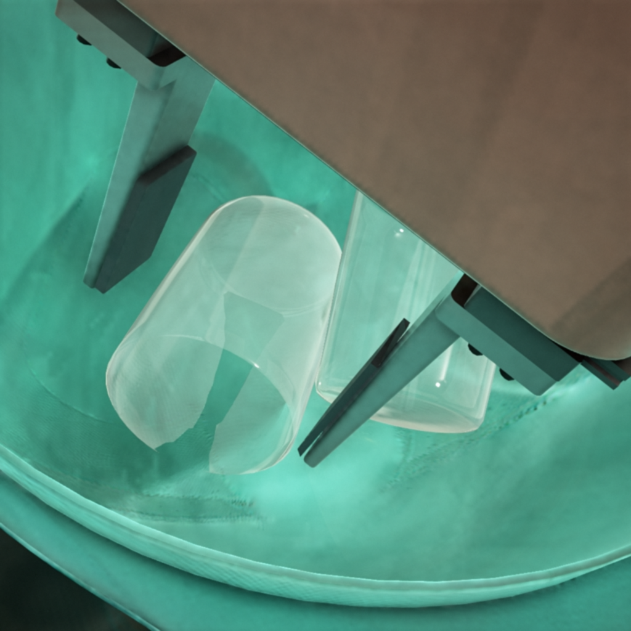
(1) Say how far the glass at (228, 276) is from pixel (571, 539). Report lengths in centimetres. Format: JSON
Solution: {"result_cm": 11.0}
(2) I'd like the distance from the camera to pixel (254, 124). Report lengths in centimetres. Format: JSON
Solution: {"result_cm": 30.0}
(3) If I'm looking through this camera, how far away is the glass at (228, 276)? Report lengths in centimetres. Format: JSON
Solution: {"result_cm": 23.2}
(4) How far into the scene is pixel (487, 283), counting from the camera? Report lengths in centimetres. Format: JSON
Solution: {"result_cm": 15.5}
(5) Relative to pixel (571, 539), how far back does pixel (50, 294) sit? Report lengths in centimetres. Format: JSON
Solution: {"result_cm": 6.0}
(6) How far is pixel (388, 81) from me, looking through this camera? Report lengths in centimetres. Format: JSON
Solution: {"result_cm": 14.2}
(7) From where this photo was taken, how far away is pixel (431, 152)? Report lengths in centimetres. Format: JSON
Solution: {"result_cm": 14.5}
